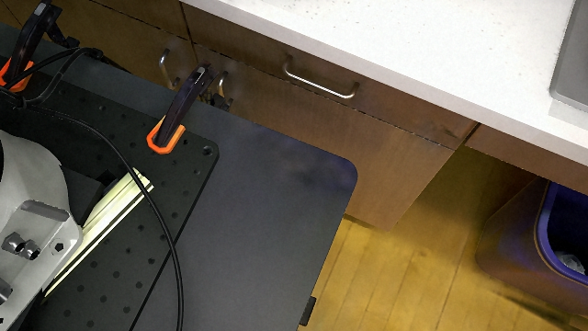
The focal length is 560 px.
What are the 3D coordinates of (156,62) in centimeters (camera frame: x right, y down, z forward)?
(-24.8, -18.5, 100.8)

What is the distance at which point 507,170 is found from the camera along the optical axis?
4.954 feet

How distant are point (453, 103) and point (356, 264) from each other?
2.762 ft

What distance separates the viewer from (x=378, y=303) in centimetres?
138.8

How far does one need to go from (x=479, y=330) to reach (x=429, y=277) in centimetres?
17.1

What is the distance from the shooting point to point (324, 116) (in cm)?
90.4

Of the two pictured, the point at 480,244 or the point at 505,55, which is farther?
the point at 480,244

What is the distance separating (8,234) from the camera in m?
0.457

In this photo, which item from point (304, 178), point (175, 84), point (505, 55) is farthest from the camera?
point (175, 84)

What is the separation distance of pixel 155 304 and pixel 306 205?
18.1 cm

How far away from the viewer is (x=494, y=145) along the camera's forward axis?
29.70 inches

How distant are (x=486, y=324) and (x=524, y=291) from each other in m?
0.127

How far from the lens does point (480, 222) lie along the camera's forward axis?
1.461 metres

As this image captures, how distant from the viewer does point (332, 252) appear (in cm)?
142.9

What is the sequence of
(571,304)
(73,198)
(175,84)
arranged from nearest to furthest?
1. (73,198)
2. (175,84)
3. (571,304)

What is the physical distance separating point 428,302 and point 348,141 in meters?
0.631

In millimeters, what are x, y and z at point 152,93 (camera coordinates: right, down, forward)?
(-159, -81, 630)

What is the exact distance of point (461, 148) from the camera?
152.9 centimetres

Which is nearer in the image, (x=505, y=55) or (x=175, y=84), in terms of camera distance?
(x=505, y=55)

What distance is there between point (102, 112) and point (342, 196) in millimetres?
275

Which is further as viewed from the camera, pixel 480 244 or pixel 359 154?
pixel 480 244

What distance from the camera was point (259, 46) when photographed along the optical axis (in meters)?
0.788

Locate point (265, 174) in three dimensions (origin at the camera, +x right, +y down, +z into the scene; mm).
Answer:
(-31, 9, 599)
